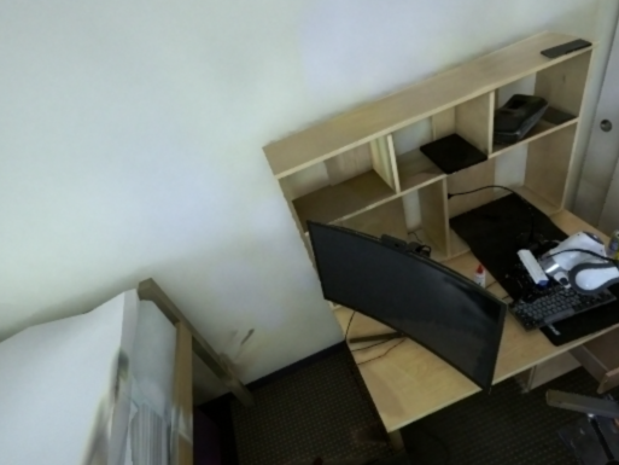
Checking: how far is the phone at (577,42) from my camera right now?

1.33 m from the camera.

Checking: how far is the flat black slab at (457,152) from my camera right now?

1.51 m from the camera.

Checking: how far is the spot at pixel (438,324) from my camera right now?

1.20 m from the camera.

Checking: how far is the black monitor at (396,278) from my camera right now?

1.24 m from the camera.

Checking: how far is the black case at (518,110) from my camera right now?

1.42 m from the camera.

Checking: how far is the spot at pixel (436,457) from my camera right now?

1.83 m from the camera.

